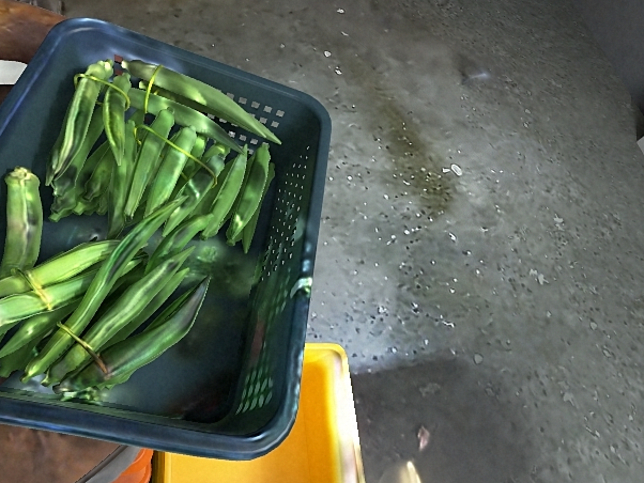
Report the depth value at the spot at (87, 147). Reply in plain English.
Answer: 426mm from the camera.
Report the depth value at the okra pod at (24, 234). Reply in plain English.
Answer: 361mm from the camera.
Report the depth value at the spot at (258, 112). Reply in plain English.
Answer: 502mm from the camera.
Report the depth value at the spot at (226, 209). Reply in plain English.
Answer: 440mm from the camera.
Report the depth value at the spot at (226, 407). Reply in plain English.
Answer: 398mm from the camera.
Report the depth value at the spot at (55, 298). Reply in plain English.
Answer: 343mm from the camera.
